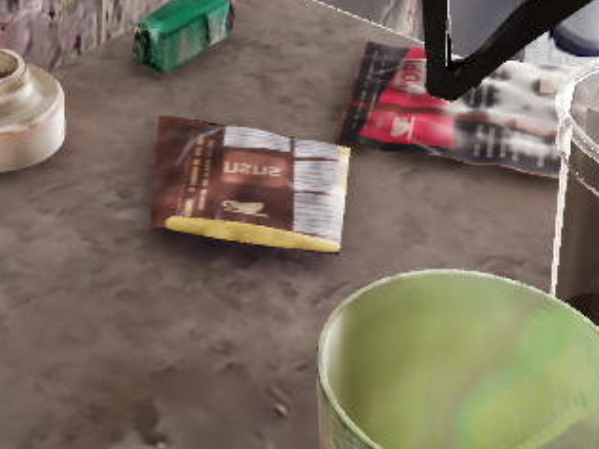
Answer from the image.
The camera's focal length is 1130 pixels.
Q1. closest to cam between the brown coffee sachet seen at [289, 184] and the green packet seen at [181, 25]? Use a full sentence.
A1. Checking the brown coffee sachet seen at [289, 184] against the green packet seen at [181, 25], the one with less depth is the brown coffee sachet.

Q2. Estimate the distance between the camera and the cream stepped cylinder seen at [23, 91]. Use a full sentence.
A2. The z-distance from the camera to the cream stepped cylinder seen at [23, 91] is 424 millimetres.

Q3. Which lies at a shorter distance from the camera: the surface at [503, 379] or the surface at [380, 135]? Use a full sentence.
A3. The nearer to the camera, of the surface at [503, 379] and the surface at [380, 135], is the surface at [503, 379].

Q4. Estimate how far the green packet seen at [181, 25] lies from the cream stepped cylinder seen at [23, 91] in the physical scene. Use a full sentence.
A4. The distance of the cream stepped cylinder seen at [23, 91] from the green packet seen at [181, 25] is about 89 millimetres.

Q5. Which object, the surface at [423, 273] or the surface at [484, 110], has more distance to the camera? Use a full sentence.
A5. Comparing how far the surface at [423, 273] and the surface at [484, 110] are from the camera, the farther is the surface at [484, 110].

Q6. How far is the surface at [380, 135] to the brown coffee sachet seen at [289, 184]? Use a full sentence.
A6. The surface at [380, 135] and the brown coffee sachet seen at [289, 184] are 59 millimetres apart.

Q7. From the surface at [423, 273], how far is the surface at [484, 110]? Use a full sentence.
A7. As the crow flies, the surface at [423, 273] to the surface at [484, 110] is 226 millimetres.

